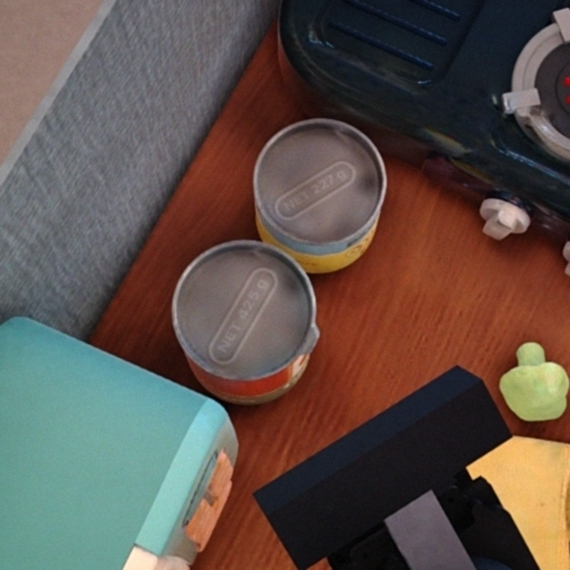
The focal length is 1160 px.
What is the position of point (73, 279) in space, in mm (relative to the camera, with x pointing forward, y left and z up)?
(560, 102, 3)

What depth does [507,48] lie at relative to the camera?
23.67 inches

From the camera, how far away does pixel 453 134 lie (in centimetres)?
59.0

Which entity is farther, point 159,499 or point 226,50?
point 226,50

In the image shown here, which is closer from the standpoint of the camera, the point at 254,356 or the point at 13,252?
the point at 13,252

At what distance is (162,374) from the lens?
0.605 metres

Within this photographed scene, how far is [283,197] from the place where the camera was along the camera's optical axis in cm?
57.7

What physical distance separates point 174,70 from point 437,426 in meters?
0.232

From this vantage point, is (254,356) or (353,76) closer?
(254,356)

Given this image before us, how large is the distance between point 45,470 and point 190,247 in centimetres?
20.6

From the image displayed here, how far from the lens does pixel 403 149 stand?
2.022 ft

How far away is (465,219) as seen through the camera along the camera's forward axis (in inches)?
24.67

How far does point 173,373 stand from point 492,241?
18.4 cm

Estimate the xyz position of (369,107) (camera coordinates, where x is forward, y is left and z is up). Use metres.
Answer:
(0.595, -0.043, 0.091)

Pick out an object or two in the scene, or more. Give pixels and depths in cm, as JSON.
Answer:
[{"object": "green toy broccoli", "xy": [527, 381], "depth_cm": 57.0}]

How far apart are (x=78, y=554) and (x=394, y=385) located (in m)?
0.222

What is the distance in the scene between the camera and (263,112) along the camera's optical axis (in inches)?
25.24

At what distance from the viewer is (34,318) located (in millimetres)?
531
